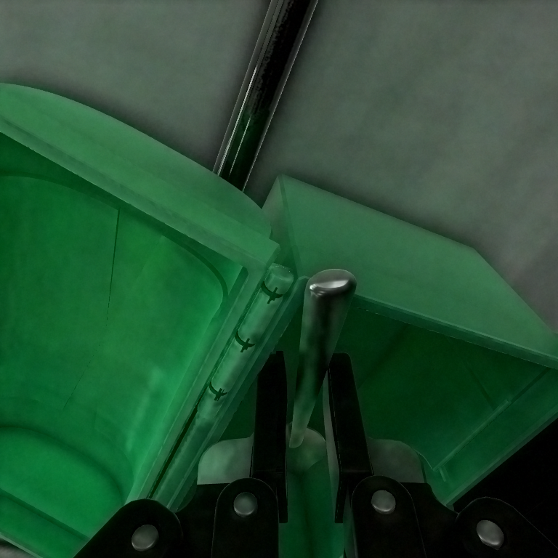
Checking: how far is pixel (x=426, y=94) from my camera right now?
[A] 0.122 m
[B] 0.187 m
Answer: [A] 0.122 m
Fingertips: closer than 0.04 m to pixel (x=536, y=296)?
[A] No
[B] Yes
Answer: [A] No
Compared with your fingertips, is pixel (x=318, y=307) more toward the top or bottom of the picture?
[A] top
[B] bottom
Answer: [A] top
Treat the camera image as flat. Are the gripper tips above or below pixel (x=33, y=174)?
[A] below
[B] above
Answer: [A] below
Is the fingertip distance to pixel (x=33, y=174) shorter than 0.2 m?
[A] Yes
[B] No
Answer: [A] Yes
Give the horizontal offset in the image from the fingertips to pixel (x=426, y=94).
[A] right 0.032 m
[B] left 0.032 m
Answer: [A] right 0.032 m
